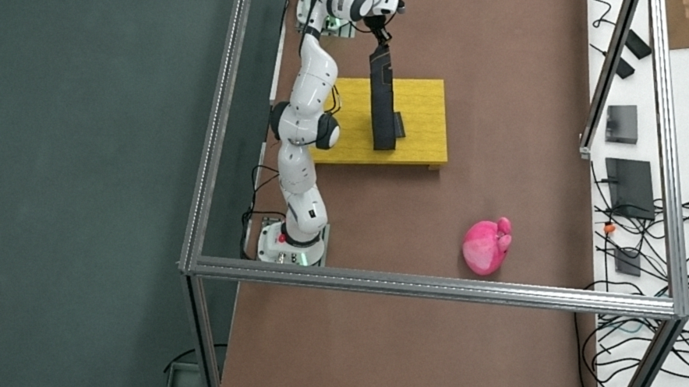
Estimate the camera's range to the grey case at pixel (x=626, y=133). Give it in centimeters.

453 cm.

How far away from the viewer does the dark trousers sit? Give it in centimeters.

411 cm.

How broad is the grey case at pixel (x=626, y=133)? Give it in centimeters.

12 cm.

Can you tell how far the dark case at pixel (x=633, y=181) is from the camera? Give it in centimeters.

443 cm.

